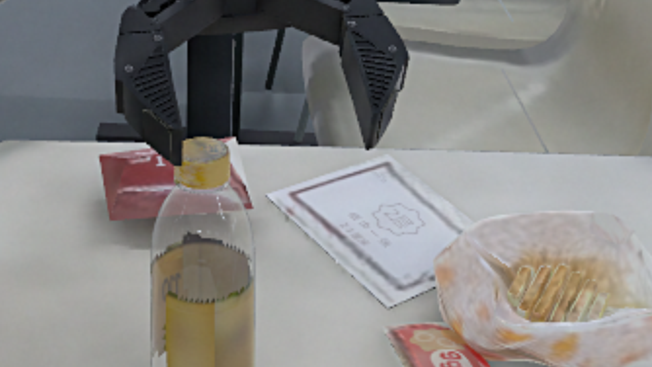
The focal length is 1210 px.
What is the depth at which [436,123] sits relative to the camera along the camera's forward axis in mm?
1758

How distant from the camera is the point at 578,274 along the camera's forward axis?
0.837 meters

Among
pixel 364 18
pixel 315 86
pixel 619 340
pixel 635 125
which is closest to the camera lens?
pixel 364 18

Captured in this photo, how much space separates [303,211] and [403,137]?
759 mm

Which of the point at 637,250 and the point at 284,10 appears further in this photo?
the point at 637,250

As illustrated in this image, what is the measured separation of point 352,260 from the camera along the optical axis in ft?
2.957

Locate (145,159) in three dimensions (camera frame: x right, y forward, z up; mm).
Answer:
(-140, 933, 19)

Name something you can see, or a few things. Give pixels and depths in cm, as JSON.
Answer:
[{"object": "red sauce packet", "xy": [440, 356], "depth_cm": 79.3}, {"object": "white napkin", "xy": [410, 227], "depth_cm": 94.5}, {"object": "clear tea bottle", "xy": [207, 293], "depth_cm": 66.9}, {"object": "white orange food wrapper", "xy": [610, 346], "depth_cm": 75.4}]

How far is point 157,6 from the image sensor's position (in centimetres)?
66.0

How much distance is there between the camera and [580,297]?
0.815 meters

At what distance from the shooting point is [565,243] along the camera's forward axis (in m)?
0.855

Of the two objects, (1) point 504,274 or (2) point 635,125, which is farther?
(2) point 635,125

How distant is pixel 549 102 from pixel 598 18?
5.79 inches

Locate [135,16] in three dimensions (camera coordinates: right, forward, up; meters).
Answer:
(-0.102, 0.648, 0.090)

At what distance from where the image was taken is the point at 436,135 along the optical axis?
172.4 cm

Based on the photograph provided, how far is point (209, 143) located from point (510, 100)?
126.2 centimetres

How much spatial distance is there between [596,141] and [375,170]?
0.821 m

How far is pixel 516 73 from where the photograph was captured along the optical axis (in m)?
1.964
